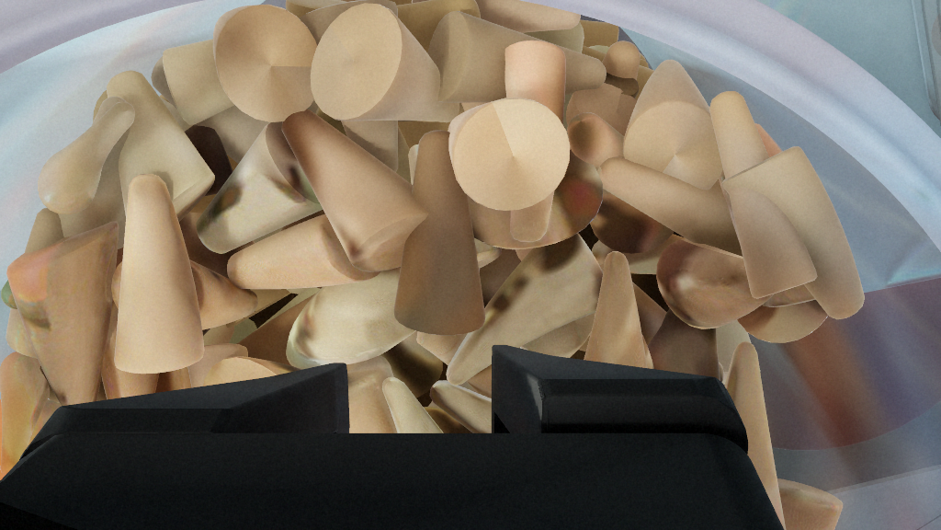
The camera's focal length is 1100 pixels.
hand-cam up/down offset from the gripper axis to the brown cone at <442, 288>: Up by 9mm
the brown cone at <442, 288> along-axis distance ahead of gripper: 24mm
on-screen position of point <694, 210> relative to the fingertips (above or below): Above
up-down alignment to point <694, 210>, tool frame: Up by 19mm
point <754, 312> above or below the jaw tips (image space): Above
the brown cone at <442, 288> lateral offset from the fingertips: Right by 3mm
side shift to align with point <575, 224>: Right by 29mm
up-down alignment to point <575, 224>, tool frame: Up by 19mm
